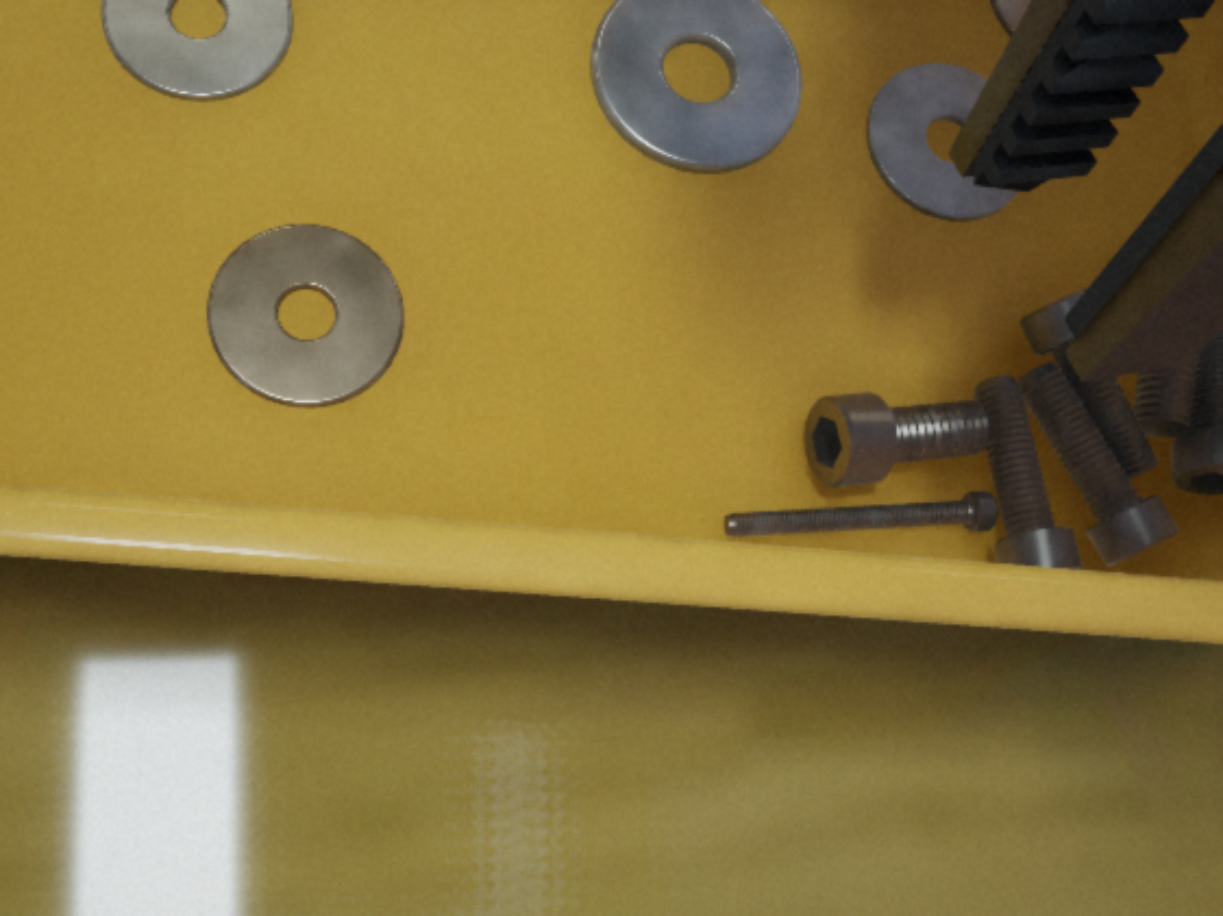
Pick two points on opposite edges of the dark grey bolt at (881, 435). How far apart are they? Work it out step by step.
Real size ≈ 2.4 cm
Edges: (805, 444), (991, 423)
Size in the image = √((991 - 805)² + (444 - 423)²) = 187 px
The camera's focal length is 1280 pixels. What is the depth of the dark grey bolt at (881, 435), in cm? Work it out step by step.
Depth = focal length × real size / size in the image = 1280 × 2.4 / 187 = 16.4 cm
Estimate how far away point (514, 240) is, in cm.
17.0
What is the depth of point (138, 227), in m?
0.16
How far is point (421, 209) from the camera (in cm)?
16.9
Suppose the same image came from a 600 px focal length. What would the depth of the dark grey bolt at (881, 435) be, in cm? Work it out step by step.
Depth = focal length × real size / size in the image = 600 × 2.4 / 187 = 7.7 cm
